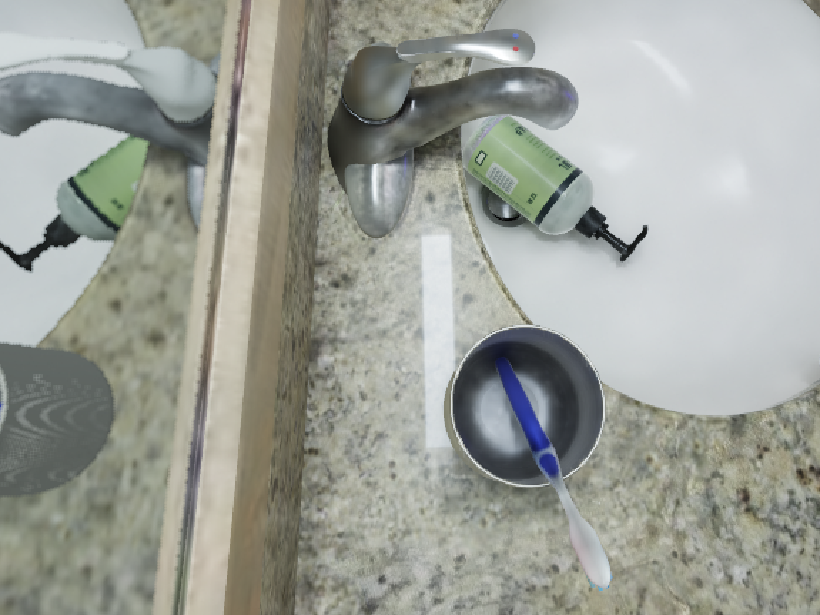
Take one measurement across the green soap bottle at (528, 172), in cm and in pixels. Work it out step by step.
True size ≈ 12.6 cm
Edges: (475, 130), (582, 216)
Size in pixels = √((582 - 475)² + (216 - 130)²) = 137 px
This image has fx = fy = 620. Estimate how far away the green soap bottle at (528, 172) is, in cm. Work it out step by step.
Depth = focal length × true size / size in pixels = 620 × 12.6 / 137 = 57.0 cm
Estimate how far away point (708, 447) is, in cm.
41.4
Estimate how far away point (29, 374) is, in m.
0.17
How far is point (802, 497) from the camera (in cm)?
40.5
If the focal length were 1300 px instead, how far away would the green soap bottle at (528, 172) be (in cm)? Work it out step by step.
Depth = focal length × true size / size in pixels = 1300 × 12.6 / 137 = 119.6 cm
